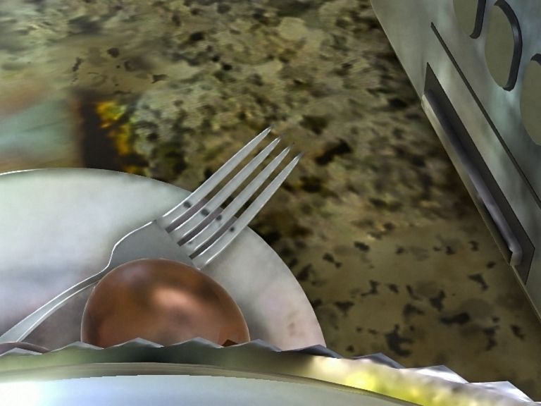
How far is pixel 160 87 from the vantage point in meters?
0.414

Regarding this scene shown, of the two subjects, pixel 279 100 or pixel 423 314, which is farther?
pixel 279 100

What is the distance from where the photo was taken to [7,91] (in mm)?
416

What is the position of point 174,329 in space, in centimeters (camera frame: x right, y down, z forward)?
(-2.6, 3.4, 27.2)

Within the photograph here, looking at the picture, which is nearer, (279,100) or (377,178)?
(377,178)

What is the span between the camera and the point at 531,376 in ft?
1.041

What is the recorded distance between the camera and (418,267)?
348 mm

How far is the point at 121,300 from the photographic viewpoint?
280mm

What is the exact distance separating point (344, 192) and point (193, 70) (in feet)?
0.306

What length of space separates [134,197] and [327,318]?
7.9 cm

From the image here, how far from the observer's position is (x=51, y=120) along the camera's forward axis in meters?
0.404

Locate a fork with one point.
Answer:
(145,240)

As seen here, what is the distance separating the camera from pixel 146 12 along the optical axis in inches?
17.64

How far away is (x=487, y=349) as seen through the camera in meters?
0.324

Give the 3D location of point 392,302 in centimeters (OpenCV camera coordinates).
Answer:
(4.1, 3.4, 33.8)

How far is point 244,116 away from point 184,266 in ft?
0.397

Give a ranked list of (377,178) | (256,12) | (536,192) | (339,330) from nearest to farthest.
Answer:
(536,192) < (339,330) < (377,178) < (256,12)

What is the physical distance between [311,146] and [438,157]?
49 mm
